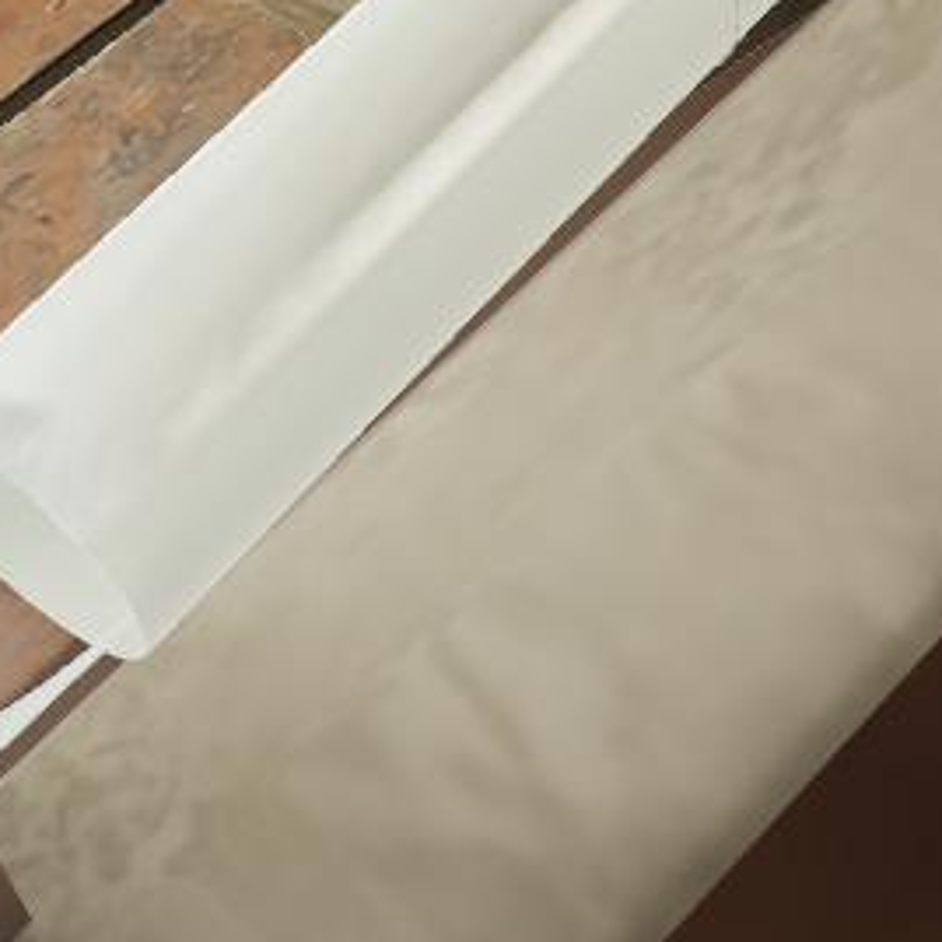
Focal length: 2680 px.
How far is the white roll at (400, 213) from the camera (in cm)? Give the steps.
True size ~ 10.0 cm
Edges: (271, 84), (487, 300)
Size in the image = sqrt((487 - 271)**2 + (300 - 84)**2) = 305 px
Distance = focal length * true size / size in the image = 2680 * 10.0 / 305 = 87.9 cm
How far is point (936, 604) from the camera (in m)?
1.407
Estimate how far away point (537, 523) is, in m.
1.435
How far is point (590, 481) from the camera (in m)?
1.452
